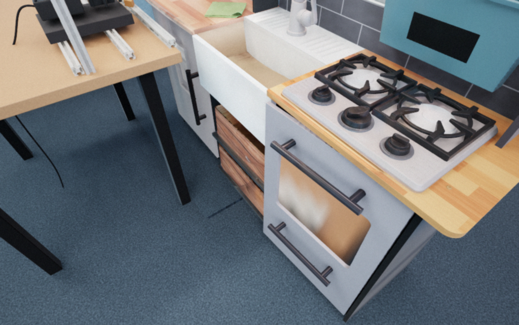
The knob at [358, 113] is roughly 4.9 cm across.
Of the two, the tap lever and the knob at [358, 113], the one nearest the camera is the knob.
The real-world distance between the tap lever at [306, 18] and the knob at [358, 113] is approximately 34.6 cm.
